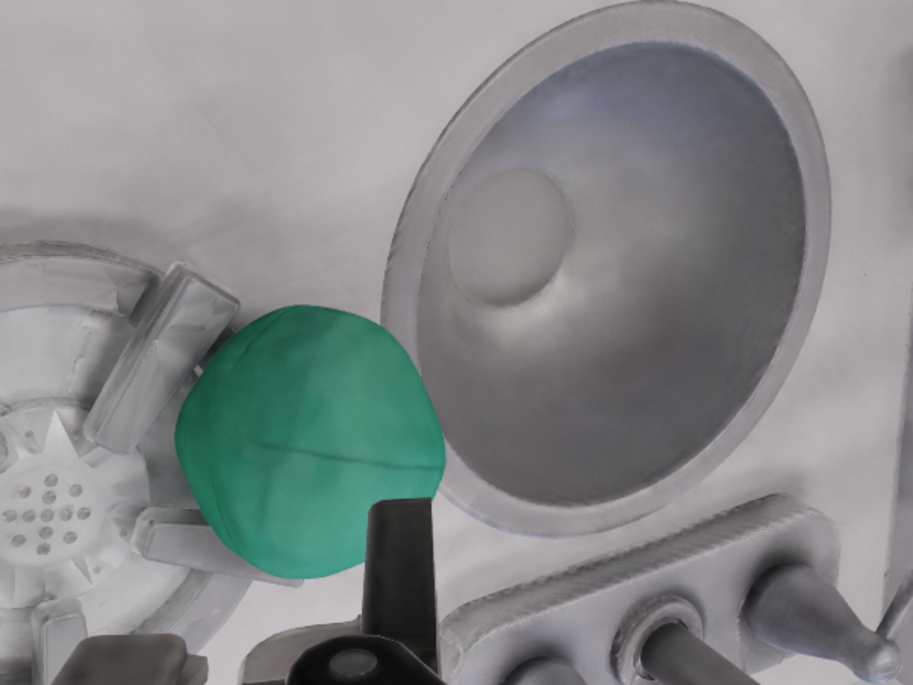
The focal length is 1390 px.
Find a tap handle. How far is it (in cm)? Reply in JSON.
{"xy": [813, 616], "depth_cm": 45.2}
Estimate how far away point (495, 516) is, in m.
0.429
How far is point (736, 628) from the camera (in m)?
0.473
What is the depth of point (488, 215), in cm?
46.6
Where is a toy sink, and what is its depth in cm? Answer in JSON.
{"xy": [533, 246], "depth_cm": 47.8}
